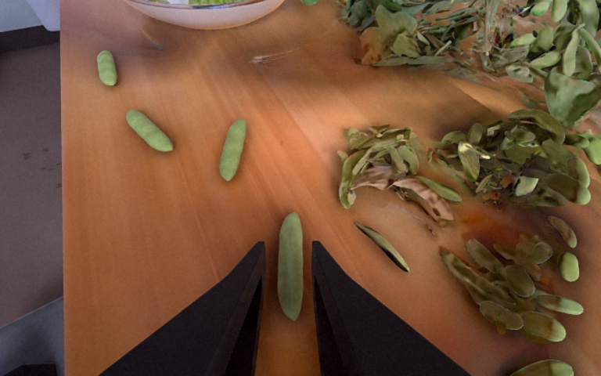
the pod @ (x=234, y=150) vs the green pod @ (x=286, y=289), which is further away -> the pod
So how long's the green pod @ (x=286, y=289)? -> 0.052 meters
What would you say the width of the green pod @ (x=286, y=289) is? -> 0.012 meters
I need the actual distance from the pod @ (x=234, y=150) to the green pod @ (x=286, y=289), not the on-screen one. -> 0.093 meters
